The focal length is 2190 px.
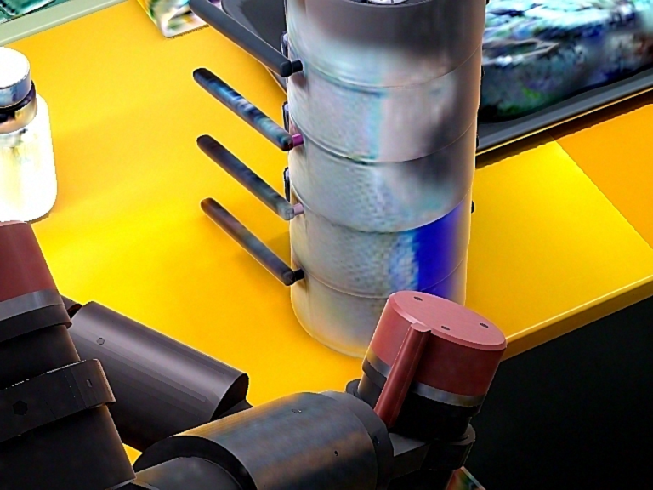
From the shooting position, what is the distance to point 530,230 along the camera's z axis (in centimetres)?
151.6

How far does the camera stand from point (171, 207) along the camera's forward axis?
1531 millimetres

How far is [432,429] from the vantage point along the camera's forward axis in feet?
3.478

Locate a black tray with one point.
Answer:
[489,142]

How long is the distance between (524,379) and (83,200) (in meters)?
0.953

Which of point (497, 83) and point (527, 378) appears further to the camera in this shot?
point (527, 378)

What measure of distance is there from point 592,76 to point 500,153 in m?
0.092

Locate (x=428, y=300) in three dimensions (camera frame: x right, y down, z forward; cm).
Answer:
(5.1, 2.8, 108.7)

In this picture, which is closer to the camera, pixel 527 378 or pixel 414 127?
pixel 414 127

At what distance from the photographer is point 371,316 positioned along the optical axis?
140.3 centimetres

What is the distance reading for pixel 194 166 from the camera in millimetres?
1559

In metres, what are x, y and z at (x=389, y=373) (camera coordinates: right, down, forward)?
(0.030, 0.062, 1.044)

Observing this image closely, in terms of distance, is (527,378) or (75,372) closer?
(75,372)

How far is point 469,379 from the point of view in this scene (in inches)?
41.49

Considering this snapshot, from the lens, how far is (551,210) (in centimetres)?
152.9

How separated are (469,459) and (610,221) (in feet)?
2.716

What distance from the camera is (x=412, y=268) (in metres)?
1.375

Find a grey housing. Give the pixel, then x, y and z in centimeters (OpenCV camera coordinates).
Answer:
(326, 310), at (0.0, 4.2, 141.5)

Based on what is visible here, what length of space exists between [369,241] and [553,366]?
1.080 metres
